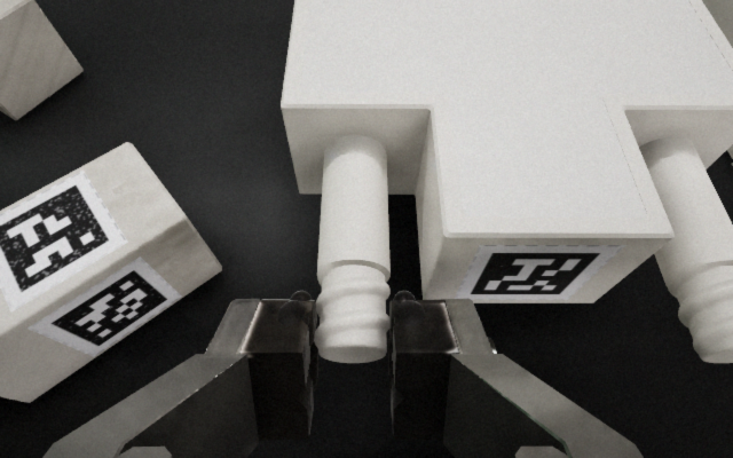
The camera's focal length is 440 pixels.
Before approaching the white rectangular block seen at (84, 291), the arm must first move 0.06 m to the left and 0.00 m up.
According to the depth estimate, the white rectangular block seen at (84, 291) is 0.10 m from the camera.
